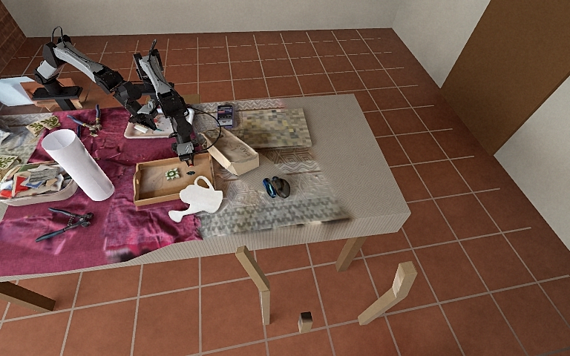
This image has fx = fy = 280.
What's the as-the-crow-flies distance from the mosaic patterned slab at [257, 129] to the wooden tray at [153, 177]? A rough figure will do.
0.49 meters

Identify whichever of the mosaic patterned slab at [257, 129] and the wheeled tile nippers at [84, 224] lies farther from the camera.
the mosaic patterned slab

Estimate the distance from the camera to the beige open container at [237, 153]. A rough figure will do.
1.12 meters

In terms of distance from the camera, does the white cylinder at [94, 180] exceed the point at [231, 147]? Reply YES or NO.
NO

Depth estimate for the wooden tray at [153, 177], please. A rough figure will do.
1.11 meters

